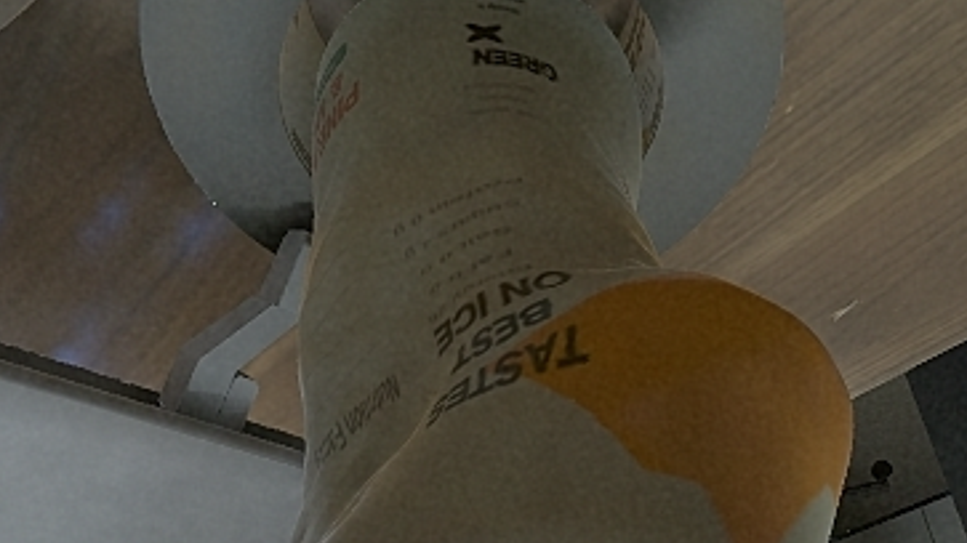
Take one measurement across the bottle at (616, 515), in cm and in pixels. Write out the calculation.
Real size ≈ 7.0 cm
Endpoints: (304, 486), (828, 535)
Apparent size = √((828 − 304)² + (535 − 486)²) = 526 px
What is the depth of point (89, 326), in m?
0.289
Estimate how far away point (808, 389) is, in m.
0.092
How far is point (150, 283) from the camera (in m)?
0.274
